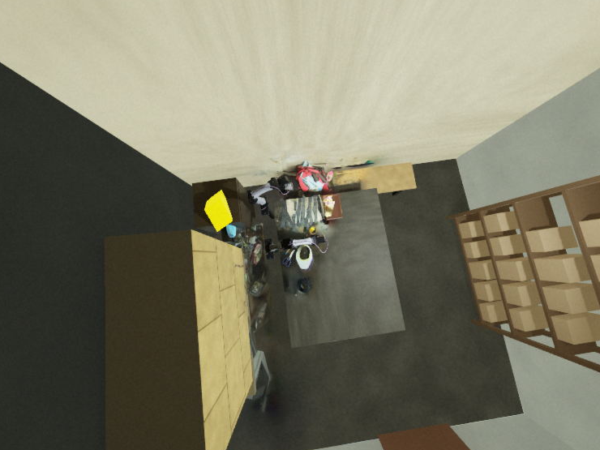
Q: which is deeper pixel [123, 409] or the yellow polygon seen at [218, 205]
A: The yellow polygon seen at [218, 205]
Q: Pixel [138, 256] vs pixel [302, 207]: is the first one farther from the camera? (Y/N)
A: N
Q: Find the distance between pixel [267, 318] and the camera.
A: About 2.66 m
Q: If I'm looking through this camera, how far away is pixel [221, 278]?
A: About 1.76 m
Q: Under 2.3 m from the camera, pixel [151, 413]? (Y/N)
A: Y
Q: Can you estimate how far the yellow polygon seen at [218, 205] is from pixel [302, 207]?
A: About 0.83 m
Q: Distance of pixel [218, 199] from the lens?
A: About 2.01 m
